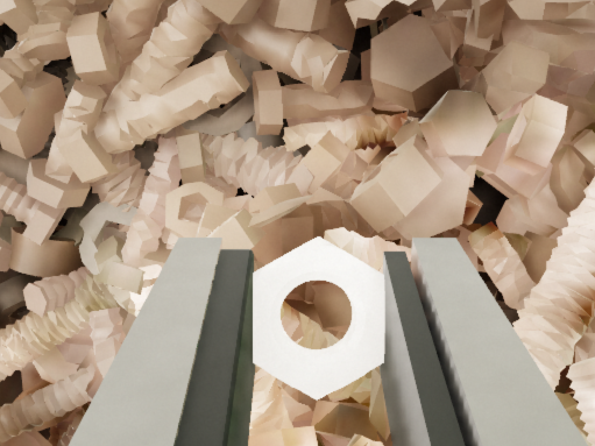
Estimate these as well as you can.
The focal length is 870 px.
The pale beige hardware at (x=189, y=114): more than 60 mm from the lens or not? Yes.
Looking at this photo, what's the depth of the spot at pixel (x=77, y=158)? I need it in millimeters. Around 141 mm.
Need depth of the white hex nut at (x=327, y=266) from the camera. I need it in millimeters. Around 78 mm.
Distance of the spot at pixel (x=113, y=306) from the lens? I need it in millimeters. Around 150 mm.
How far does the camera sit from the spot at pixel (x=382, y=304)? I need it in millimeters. Around 78 mm.
